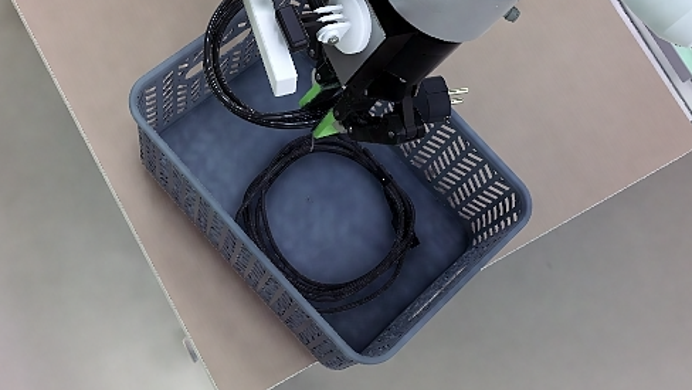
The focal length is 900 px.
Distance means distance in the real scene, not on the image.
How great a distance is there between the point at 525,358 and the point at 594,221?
0.352 meters

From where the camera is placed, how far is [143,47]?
89.3 centimetres

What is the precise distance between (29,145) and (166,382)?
0.530m

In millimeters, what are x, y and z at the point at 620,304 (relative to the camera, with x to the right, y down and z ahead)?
(584, 233, 1932)

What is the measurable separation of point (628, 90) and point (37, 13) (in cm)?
63.2

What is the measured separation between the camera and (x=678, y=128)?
3.307 ft

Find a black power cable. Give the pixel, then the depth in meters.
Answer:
(231,101), 0.701 meters

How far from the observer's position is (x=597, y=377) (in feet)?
6.128

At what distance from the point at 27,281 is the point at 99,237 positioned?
0.153m

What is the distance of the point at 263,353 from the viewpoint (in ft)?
2.714

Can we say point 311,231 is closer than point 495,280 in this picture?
Yes

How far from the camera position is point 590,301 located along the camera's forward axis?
1.918 m

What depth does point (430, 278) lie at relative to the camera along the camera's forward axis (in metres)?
0.884

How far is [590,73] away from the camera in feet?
3.294

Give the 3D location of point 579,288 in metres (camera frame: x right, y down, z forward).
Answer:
(0.494, 0.198, 1.921)

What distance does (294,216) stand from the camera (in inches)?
34.32

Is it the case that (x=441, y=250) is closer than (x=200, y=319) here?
No

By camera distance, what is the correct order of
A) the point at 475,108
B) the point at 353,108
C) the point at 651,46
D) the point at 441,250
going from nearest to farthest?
the point at 353,108 → the point at 441,250 → the point at 475,108 → the point at 651,46
